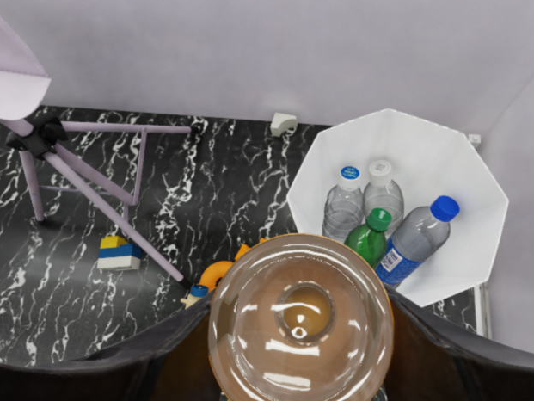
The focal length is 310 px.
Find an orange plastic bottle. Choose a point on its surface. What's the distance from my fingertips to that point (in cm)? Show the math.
Where the fingertips would meet: pixel (302, 275), depth ≈ 14.0 cm
Orange plastic bottle: pixel (271, 344), depth ≈ 10.5 cm
Forward = object depth − fingertip depth = 10.5 − 14.0 = -3.5 cm
Right of the fingertips ≈ -1.0 cm
Down from the fingertips ≈ 1.6 cm
Total distance = √(forward² + right² + down²) = √((-3.5)² + (-1.0)² + 1.6²) = 4.0 cm
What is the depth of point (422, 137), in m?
0.38
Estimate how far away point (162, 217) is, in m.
0.65
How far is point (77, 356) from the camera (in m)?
0.56
